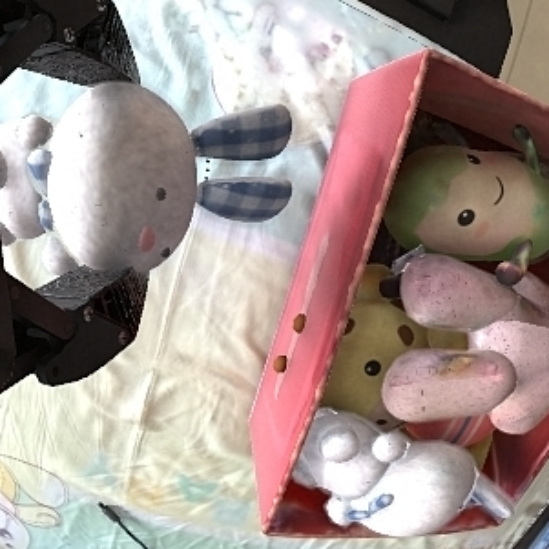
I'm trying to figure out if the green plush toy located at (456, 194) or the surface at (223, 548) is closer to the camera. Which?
green plush toy located at (456, 194)
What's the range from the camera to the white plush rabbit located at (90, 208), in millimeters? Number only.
138
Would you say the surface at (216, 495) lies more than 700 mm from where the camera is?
no
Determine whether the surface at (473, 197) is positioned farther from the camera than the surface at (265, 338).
no
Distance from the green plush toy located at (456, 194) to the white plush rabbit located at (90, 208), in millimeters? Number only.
175
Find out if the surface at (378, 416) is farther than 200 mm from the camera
yes
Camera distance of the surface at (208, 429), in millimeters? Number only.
356
